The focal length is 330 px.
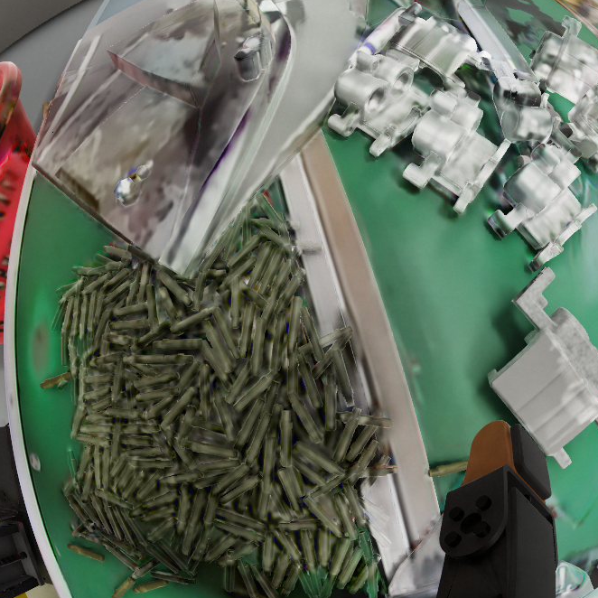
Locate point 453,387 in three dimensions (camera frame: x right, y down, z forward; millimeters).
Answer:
(92, 53, 180)

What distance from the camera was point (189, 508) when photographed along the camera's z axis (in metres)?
0.165

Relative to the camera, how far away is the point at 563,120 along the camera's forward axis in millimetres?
231

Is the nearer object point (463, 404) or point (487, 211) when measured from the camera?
point (463, 404)

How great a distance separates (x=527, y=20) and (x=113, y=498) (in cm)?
73.6

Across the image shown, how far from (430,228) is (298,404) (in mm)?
141

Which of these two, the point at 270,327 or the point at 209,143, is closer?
the point at 270,327

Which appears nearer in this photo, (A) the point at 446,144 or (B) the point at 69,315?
(A) the point at 446,144

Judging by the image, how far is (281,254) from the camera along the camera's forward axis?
200mm

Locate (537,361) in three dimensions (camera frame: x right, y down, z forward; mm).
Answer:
(127, 35, 146)

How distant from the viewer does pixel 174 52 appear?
0.230 meters

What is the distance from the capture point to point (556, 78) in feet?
0.631

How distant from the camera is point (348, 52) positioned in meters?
0.253

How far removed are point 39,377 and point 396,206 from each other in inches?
11.60

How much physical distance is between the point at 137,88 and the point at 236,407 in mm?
311

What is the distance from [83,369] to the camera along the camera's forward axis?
19.4cm

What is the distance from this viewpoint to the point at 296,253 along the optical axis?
199 millimetres
